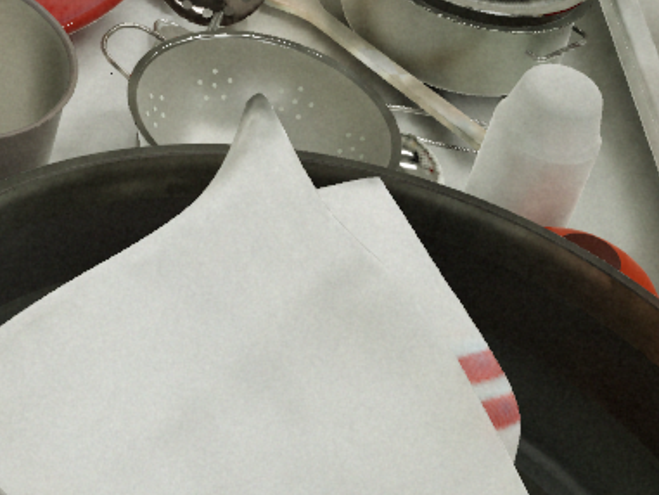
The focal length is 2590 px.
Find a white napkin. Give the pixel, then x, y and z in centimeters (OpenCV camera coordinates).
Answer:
(270, 431), at (-1.6, 5.0, 70.2)

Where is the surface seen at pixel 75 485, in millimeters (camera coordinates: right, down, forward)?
(-65, 61, 665)

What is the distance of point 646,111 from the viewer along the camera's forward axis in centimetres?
100.5

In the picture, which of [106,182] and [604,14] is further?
[604,14]

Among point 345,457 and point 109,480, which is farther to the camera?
point 345,457

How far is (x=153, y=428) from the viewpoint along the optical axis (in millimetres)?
682

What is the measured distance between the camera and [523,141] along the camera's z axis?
0.893 metres

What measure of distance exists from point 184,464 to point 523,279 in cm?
20.6

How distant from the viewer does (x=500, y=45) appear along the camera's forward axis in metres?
0.984

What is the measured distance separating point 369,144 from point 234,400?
23.0cm

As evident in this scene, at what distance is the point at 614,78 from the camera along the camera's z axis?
1038 millimetres

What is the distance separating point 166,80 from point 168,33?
0.060m

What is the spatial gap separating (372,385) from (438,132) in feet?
0.884

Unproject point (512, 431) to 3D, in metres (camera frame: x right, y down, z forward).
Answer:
(0.054, 0.054, 0.766)

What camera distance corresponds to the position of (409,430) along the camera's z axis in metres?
0.727

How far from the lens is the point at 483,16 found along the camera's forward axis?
104.3 centimetres

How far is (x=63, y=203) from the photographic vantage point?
81.5 cm

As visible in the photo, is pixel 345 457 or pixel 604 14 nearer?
pixel 345 457
